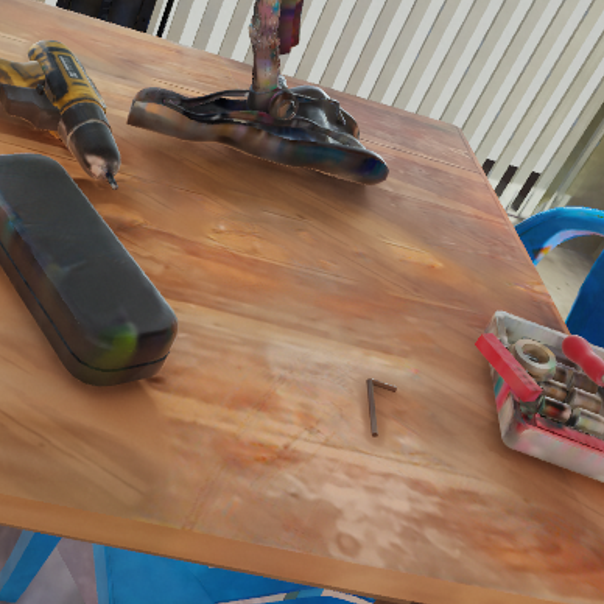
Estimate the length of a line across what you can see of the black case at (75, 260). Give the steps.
True size ≈ 8.7 cm
Opposite edges: (23, 300), (113, 232)
Size in the image = √((113 - 23)² + (300 - 232)²) = 113 px
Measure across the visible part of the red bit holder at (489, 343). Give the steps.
True size ≈ 6.5 cm
Opposite edges: (481, 334), (535, 398)
Size in the image = √((535 - 481)² + (398 - 334)²) = 84 px
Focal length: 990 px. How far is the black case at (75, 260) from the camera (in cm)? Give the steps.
Depth = focal length × true size / size in the image = 990 × 8.7 / 113 = 76.2 cm
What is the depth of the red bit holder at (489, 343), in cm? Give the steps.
Depth = focal length × true size / size in the image = 990 × 6.5 / 84 = 76.6 cm
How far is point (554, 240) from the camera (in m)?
1.124
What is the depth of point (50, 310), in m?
0.677
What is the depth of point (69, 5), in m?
1.460
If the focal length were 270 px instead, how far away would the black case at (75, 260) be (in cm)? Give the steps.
Depth = focal length × true size / size in the image = 270 × 8.7 / 113 = 20.8 cm
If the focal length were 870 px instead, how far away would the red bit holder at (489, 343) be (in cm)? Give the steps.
Depth = focal length × true size / size in the image = 870 × 6.5 / 84 = 67.3 cm
